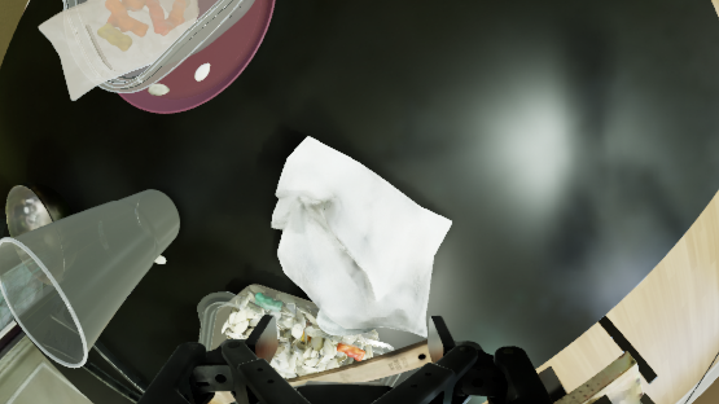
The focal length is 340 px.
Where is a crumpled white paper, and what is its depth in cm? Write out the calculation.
Pixel: (363, 284)
Edge pixels: (272, 221), (433, 257)
Apparent size = sqrt((433 - 272)^2 + (257 - 221)^2) = 165 px
Actual size: about 14.6 cm
Depth = focal length * actual size / apparent size = 340 * 14.6 / 165 = 30.1 cm
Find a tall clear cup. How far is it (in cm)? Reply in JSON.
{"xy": [36, 276], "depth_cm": 16.2}
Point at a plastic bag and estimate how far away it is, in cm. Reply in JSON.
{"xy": [135, 13], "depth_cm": 17.3}
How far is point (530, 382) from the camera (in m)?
0.099
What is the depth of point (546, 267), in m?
0.312
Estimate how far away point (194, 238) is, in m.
0.301
